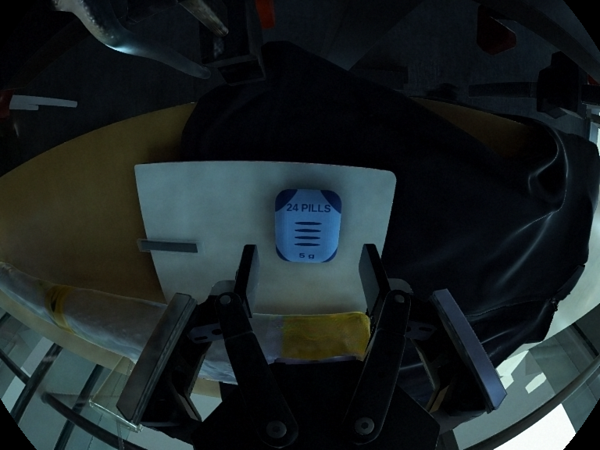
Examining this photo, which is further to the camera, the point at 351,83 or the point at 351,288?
the point at 351,288

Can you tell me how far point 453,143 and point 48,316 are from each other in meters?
0.481

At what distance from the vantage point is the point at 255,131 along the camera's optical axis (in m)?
0.149

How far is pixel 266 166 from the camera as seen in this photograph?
0.505ft

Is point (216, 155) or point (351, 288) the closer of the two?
point (216, 155)

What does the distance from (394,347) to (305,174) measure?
0.117 metres

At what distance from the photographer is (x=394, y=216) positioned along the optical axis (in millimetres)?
171

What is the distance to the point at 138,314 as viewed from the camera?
0.574 feet

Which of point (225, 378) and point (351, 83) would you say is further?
point (225, 378)

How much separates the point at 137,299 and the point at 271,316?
0.138 meters

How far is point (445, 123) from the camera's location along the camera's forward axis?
0.454 feet

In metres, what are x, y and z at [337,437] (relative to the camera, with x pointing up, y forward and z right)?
(-0.064, 0.051, 0.011)

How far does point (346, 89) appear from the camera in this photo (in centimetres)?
13.0

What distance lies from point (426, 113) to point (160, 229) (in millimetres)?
225

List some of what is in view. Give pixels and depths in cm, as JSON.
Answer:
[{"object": "long translucent tube", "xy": [121, 320], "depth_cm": 16.7}, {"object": "light blue box", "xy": [301, 226], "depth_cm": 14.8}]

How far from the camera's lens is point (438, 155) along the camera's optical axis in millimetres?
139

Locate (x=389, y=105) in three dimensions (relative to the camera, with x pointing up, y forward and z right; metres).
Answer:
(0.079, 0.137, 0.059)

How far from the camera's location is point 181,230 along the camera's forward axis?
0.577 ft
